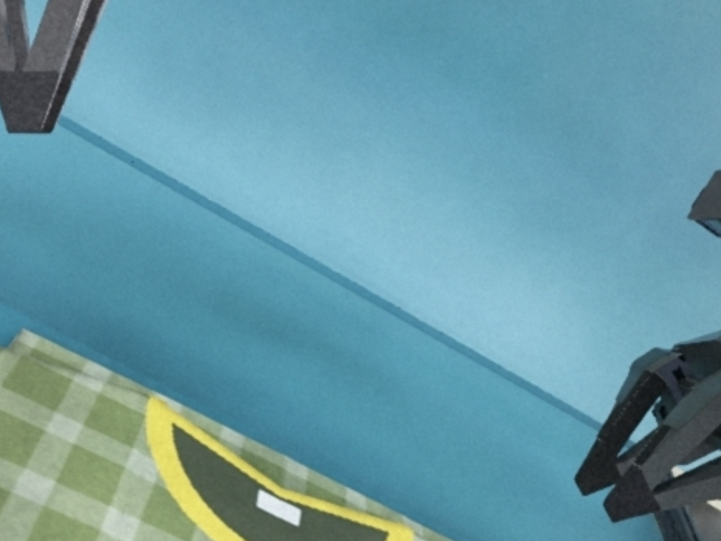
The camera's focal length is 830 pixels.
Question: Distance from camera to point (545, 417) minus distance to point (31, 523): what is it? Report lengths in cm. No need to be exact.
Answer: 39 centimetres

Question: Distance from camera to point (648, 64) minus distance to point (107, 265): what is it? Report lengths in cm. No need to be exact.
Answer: 8 centimetres

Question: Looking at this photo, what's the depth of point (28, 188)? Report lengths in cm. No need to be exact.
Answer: 56 centimetres

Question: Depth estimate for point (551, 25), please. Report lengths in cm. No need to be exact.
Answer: 62 centimetres

